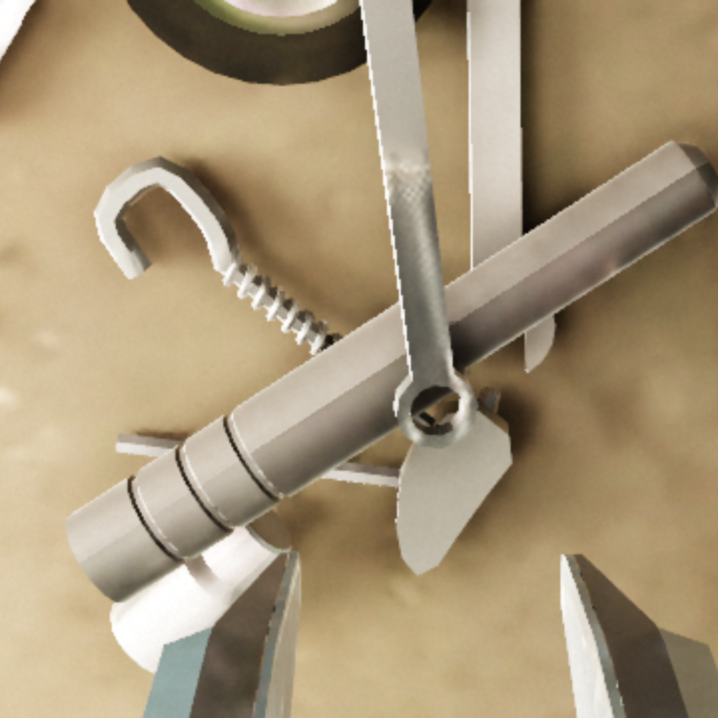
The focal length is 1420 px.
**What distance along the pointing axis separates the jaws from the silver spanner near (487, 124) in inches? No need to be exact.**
3 inches.

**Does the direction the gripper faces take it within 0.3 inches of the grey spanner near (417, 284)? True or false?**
False.

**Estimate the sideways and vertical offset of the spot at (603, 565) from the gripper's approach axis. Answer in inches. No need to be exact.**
2 inches right / 2 inches down.

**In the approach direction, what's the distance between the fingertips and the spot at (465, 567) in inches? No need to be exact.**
4 inches.

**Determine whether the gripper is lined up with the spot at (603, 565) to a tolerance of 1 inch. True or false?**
False.

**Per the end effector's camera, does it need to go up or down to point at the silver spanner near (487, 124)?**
Up.

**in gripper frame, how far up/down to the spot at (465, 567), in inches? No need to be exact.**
2 inches down.

